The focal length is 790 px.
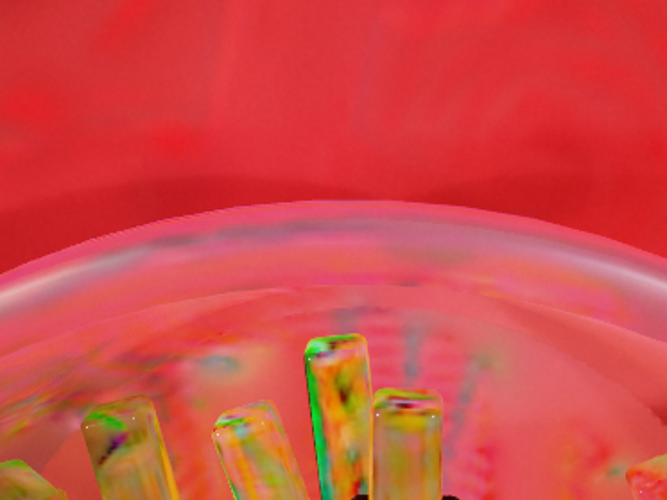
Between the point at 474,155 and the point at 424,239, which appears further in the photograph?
the point at 474,155

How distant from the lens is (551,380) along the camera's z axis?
123 millimetres

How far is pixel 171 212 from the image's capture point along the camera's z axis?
0.12 meters

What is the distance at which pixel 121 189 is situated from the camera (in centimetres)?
12.4

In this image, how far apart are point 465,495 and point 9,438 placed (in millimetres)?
69

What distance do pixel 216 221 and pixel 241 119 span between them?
4.8 cm

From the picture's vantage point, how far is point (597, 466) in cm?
12.5

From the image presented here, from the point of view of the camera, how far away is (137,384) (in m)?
0.13

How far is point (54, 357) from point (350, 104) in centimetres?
5.3

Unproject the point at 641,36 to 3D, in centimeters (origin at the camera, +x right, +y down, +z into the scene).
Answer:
(4.6, -3.2, 11.2)

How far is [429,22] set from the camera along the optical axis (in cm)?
11.5

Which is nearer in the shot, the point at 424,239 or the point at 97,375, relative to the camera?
the point at 424,239

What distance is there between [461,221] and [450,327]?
52 mm

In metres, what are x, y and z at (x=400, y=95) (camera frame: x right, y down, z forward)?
(0.010, -0.023, 0.117)

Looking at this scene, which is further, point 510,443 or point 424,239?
point 510,443

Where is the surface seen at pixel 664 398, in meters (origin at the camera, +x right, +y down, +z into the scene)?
(0.052, 0.023, 0.121)

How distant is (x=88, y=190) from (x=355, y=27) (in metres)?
0.05

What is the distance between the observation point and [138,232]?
7.7 cm

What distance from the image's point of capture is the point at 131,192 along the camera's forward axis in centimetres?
12.4

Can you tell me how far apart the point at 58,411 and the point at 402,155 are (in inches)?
2.58

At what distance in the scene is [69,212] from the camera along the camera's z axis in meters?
0.13
